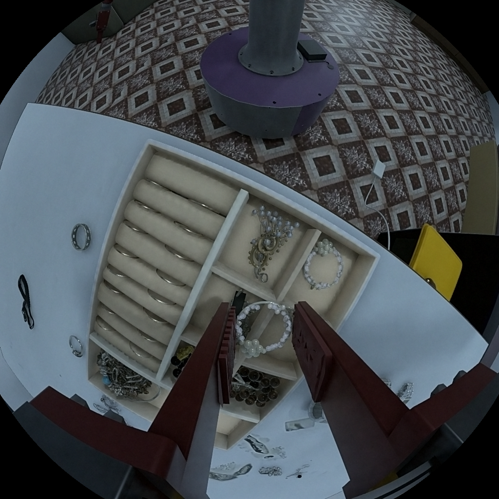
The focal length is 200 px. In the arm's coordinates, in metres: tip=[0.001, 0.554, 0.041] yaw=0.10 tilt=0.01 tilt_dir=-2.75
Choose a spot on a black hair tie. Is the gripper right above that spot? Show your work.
Black hair tie: pixel (28, 289)
Going straight down, the gripper lands at: (260, 301)
Offset right in the image: about -0.279 m
Offset up in the image: about -0.016 m, after correcting for the viewing angle (in raw pixels, the point is above the landing spot)
Image right, in the arm's axes = (cos(yaw), sin(yaw)) = (cos(0.10), sin(0.10)) = (0.995, 0.100)
Image up, in the arm's axes = (-sin(yaw), cos(yaw)) = (-0.100, 0.995)
Move = offset right * image right + offset up * image up = -0.279 * (0.995, 0.100) + (-0.016) * (-0.100, 0.995) = (-0.276, -0.044) m
Goal = tip + move = (0.001, 0.554) + (-0.276, -0.044) = (-0.275, 0.510) m
Length of the move = sqrt((-0.276)^2 + (-0.044)^2) = 0.279 m
Lined up (within 0.02 m)? 0.279 >= 0.02, so no
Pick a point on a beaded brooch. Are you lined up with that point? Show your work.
Beaded brooch: pixel (268, 213)
Going straight down, the gripper lands at: (260, 301)
Offset right in the image: about 0.004 m
Offset up in the image: about 0.055 m
Image right, in the arm's axes = (cos(yaw), sin(yaw)) = (cos(0.10), sin(0.10)) = (0.995, 0.100)
Image up, in the arm's axes = (-sin(yaw), cos(yaw)) = (-0.100, 0.995)
Move = offset right * image right + offset up * image up = 0.004 * (0.995, 0.100) + 0.055 * (-0.100, 0.995) = (-0.002, 0.055) m
Goal = tip + move = (0.001, 0.554) + (-0.002, 0.055) = (-0.001, 0.609) m
Length of the move = sqrt((-0.002)^2 + 0.055^2) = 0.055 m
Lined up (within 0.02 m)? 0.055 >= 0.02, so no
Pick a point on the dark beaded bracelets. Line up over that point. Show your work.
Dark beaded bracelets: pixel (241, 377)
Going straight down, the gripper lands at: (260, 301)
Offset right in the image: about -0.013 m
Offset up in the image: about -0.055 m
Image right, in the arm's axes = (cos(yaw), sin(yaw)) = (cos(0.10), sin(0.10)) = (0.995, 0.100)
Image up, in the arm's axes = (-sin(yaw), cos(yaw)) = (-0.100, 0.995)
Move = offset right * image right + offset up * image up = -0.013 * (0.995, 0.100) + (-0.055) * (-0.100, 0.995) = (-0.007, -0.056) m
Goal = tip + move = (0.001, 0.554) + (-0.007, -0.056) = (-0.006, 0.498) m
Length of the move = sqrt((-0.007)^2 + (-0.056)^2) = 0.056 m
Lined up before the move (within 0.02 m)? 0.056 >= 0.02, so no
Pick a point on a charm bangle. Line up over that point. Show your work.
Charm bangle: pixel (105, 380)
Going straight down, the gripper lands at: (260, 301)
Offset right in the image: about -0.135 m
Offset up in the image: about -0.082 m
Image right, in the arm's axes = (cos(yaw), sin(yaw)) = (cos(0.10), sin(0.10)) = (0.995, 0.100)
Image up, in the arm's axes = (-sin(yaw), cos(yaw)) = (-0.100, 0.995)
Move = offset right * image right + offset up * image up = -0.135 * (0.995, 0.100) + (-0.082) * (-0.100, 0.995) = (-0.126, -0.095) m
Goal = tip + move = (0.001, 0.554) + (-0.126, -0.095) = (-0.125, 0.459) m
Length of the move = sqrt((-0.126)^2 + (-0.095)^2) = 0.158 m
Lined up before the move (within 0.02 m)? 0.158 >= 0.02, so no
